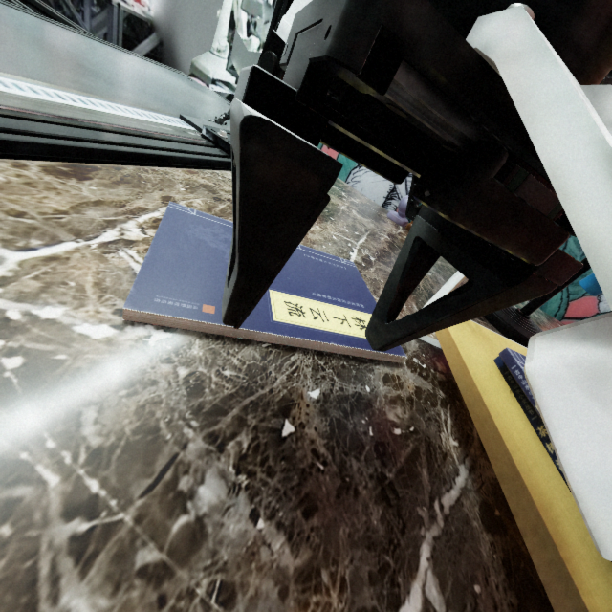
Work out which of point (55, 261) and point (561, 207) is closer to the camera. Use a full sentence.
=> Measured from the camera, the closer of point (55, 261) and point (561, 207) is point (561, 207).
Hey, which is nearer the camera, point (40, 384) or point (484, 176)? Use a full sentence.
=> Of point (40, 384) and point (484, 176), the lower depth value goes to point (484, 176).
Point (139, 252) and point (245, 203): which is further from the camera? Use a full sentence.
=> Depth comparison of point (139, 252) and point (245, 203): the farther is point (139, 252).
